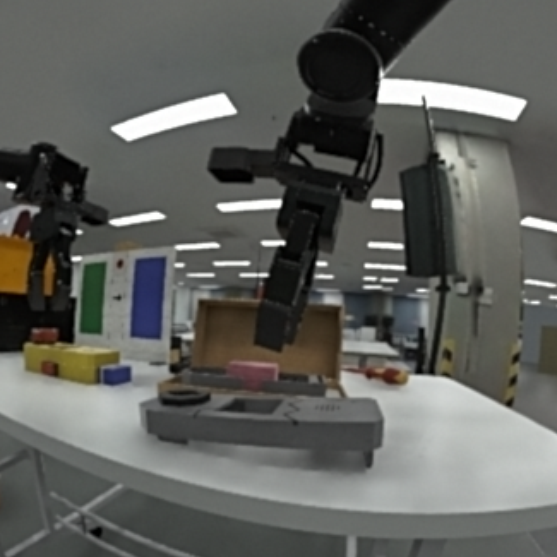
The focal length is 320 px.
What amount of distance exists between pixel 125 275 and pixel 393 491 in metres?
0.681

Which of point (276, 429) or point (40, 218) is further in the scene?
point (40, 218)

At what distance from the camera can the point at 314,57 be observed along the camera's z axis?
0.231 m

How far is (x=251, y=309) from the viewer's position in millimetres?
532

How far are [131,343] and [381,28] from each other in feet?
2.289

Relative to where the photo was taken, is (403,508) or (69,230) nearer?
(403,508)

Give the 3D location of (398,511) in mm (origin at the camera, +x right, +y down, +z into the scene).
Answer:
(67, 120, 126)

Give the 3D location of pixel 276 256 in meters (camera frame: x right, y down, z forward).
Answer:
(-0.001, -0.019, 0.265)

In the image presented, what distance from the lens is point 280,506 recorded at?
0.138 m

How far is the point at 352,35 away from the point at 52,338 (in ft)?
1.888

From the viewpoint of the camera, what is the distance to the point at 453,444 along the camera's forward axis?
0.731ft

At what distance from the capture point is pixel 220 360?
0.511 meters

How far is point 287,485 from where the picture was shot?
157 millimetres

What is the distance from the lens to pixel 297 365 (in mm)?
498

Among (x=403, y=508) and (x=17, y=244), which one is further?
(x=17, y=244)

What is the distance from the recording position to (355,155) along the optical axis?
329 mm

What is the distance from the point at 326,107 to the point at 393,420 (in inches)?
13.43
